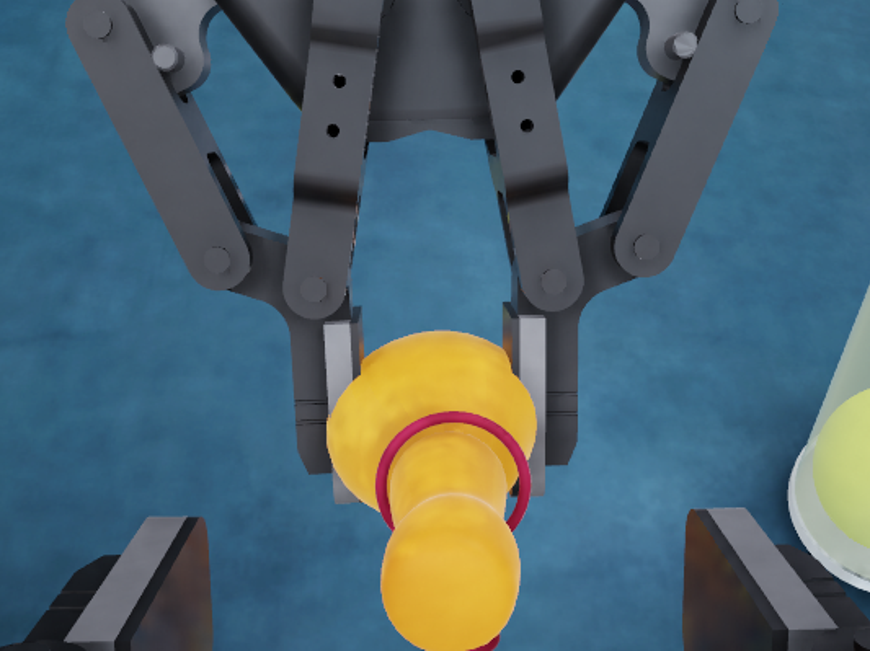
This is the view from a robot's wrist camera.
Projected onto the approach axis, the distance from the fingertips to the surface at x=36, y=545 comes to 29 cm.
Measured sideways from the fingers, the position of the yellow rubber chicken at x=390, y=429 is 1 cm to the left.
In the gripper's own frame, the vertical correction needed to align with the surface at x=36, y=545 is 11 cm down.
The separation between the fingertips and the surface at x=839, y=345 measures 41 cm.
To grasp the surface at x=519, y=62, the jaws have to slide right.
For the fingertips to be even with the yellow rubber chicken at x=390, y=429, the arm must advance 6 cm.
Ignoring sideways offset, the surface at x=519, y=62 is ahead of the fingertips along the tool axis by 8 cm.
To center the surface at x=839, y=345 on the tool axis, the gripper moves 18 cm to the right and 5 cm down.
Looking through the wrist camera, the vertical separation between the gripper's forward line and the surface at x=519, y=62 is 7 cm up.
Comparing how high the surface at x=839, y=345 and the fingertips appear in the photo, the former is higher.
